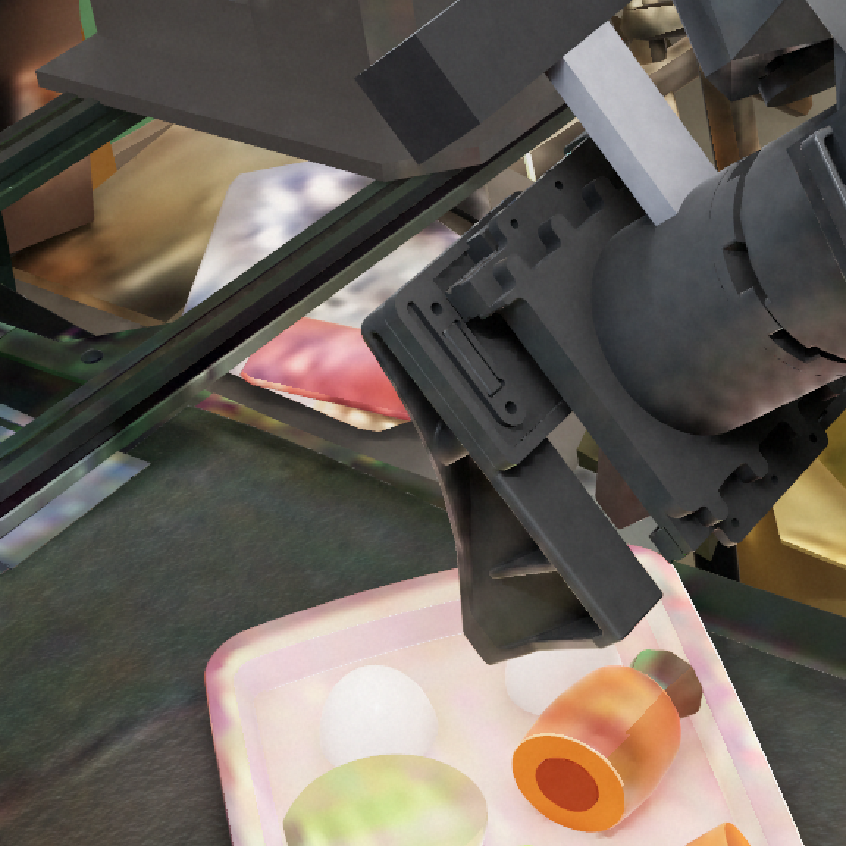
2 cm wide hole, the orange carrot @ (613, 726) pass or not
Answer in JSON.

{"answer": false}

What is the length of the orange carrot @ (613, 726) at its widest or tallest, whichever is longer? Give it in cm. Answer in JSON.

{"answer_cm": 6.0}

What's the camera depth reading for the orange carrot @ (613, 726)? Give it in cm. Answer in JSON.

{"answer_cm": 79.0}

